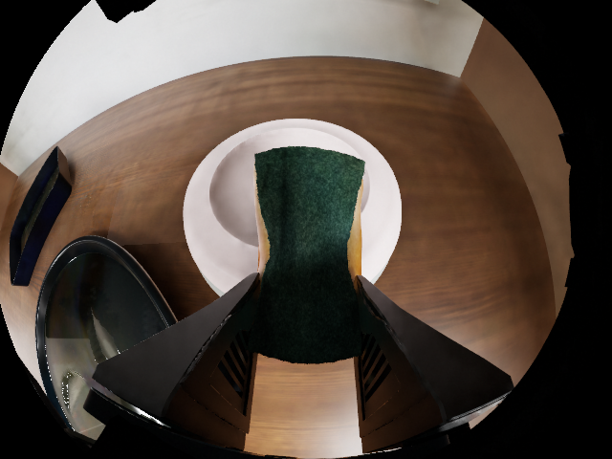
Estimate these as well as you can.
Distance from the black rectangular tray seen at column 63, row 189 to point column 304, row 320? About 435 millimeters apart.
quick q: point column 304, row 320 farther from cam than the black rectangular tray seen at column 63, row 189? No
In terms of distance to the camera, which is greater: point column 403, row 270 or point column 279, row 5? Point column 279, row 5 is further.
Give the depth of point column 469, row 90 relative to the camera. Estimated at 276 millimeters.
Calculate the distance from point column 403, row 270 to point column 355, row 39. I get 364 millimeters.
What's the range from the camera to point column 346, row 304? I'd say 81 millimeters.
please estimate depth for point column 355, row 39 About 259 millimeters.
